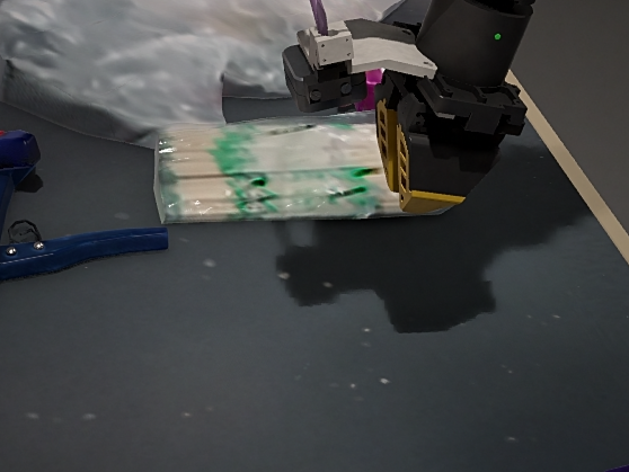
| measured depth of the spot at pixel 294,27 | 123.7 cm |
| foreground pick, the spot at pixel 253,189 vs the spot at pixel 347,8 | the spot at pixel 253,189 |
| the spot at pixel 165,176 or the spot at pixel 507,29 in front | the spot at pixel 507,29 |
